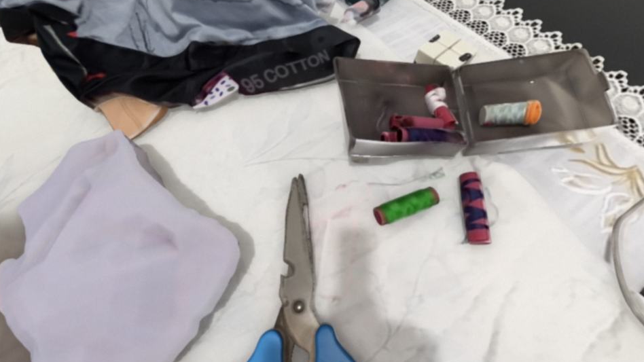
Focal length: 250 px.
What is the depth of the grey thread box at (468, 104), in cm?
20.7
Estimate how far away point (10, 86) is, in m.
0.266
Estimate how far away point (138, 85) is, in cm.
22.3
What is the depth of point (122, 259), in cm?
15.4
